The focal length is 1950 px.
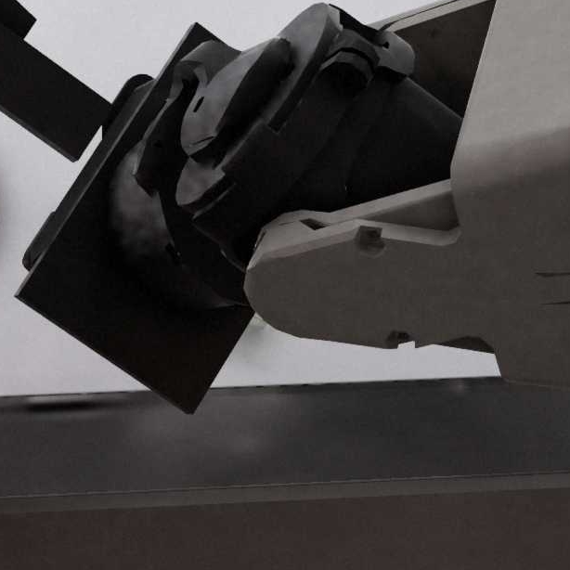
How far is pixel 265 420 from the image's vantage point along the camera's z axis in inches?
28.72

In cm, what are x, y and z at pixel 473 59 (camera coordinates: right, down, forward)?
(4.8, -5.8, 49.8)

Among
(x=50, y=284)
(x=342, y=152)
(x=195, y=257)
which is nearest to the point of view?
(x=342, y=152)

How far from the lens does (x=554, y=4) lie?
44.9cm

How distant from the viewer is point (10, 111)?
1.848 ft

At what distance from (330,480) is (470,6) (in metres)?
0.280

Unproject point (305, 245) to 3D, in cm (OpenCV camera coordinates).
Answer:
(0.5, -0.9, 44.4)

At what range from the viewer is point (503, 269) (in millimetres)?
433

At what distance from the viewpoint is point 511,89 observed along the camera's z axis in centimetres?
43.0

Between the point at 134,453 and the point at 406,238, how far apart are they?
0.307 meters

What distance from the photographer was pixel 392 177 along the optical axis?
460 millimetres

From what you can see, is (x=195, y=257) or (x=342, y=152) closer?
(x=342, y=152)

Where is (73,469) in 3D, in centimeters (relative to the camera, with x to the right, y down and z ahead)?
(-7.8, 6.8, 71.8)

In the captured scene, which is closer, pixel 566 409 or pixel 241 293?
pixel 241 293

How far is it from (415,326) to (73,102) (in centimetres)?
16.3

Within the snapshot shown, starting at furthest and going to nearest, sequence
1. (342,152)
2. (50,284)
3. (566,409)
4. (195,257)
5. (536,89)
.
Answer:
(566,409) → (50,284) → (195,257) → (342,152) → (536,89)

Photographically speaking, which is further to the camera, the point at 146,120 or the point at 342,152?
the point at 146,120

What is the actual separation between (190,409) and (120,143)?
0.275 feet

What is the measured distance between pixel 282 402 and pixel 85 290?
0.540 ft

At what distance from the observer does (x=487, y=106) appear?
0.430 metres

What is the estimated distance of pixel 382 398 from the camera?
2.414 ft

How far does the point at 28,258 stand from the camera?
1.988ft

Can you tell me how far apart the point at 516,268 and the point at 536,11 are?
6.3 cm
